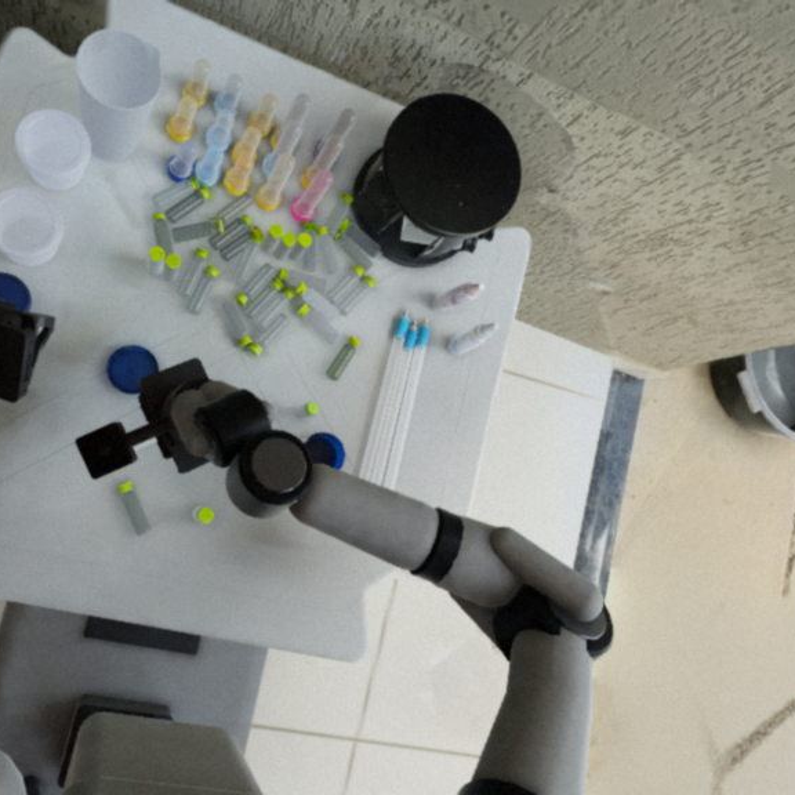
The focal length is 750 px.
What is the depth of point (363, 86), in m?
1.134
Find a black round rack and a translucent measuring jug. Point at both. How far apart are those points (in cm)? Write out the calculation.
Black round rack: at (442, 180), depth ≈ 92.9 cm
Translucent measuring jug: at (105, 98), depth ≈ 92.3 cm
Offset in the image plane ≈ 42.6 cm
Depth offset = 92.9 - 92.3 = 0.6 cm
Distance = √(offset in the image plane² + depth offset²) = √(42.6² + 0.6²) = 42.6 cm
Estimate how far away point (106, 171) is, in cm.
94.8
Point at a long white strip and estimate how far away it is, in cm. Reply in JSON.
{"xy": [391, 420], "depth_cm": 101.3}
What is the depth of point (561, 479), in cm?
188.2
